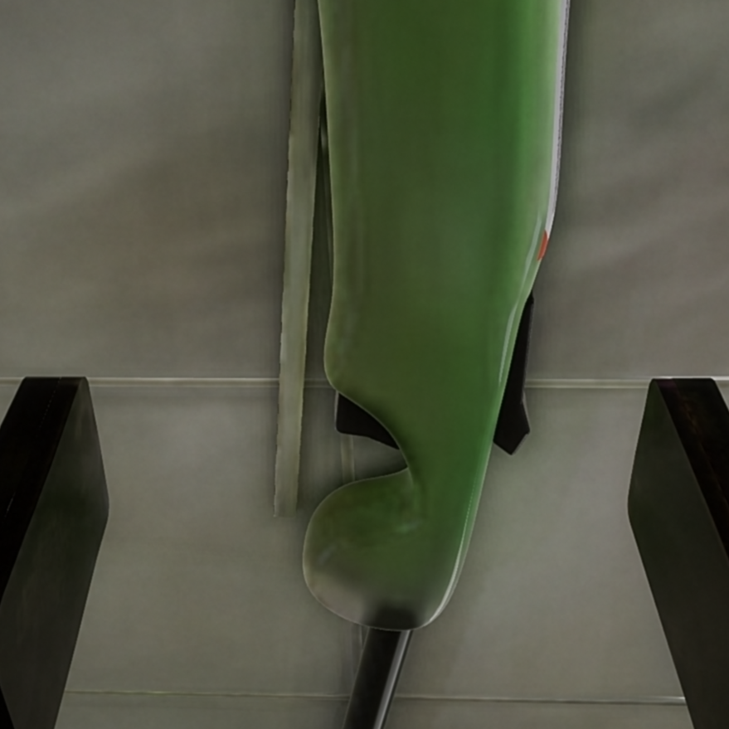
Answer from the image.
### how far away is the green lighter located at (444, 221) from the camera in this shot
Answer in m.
about 0.177 metres

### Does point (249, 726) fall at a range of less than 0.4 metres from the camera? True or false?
true

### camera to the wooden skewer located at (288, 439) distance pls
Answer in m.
about 0.234 metres

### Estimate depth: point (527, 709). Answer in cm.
about 29.6 centimetres

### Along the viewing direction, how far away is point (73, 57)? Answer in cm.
about 18.3 centimetres

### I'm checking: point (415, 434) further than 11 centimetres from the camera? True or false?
true

